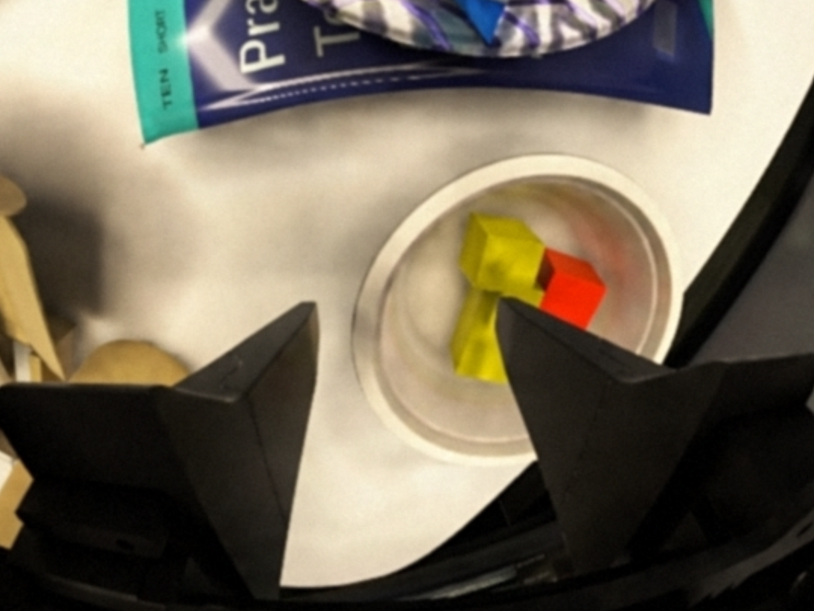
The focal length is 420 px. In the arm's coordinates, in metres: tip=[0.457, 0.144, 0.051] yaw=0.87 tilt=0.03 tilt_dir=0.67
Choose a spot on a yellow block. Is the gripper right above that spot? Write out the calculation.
Yellow block: at (508, 269)
Going straight down, the gripper lands at: (395, 261)
Offset right in the image ≈ 0.054 m
Offset up in the image ≈ -0.016 m
Image right, in the arm's axes = (cos(yaw), sin(yaw)) = (cos(0.87), sin(0.87)) = (0.645, 0.764)
Image up, in the arm's axes = (-sin(yaw), cos(yaw)) = (-0.764, 0.645)
Move = offset right × image right + offset up × image up = 0.054 × (0.645, 0.764) + (-0.016) × (-0.764, 0.645) = (0.047, 0.031) m
Goal = tip + move = (0.457, 0.144) + (0.047, 0.031) = (0.504, 0.175) m
Length of the move = √(0.047² + 0.031²) = 0.056 m
Lined up (within 0.02 m)? 0.056 ≥ 0.02, so no
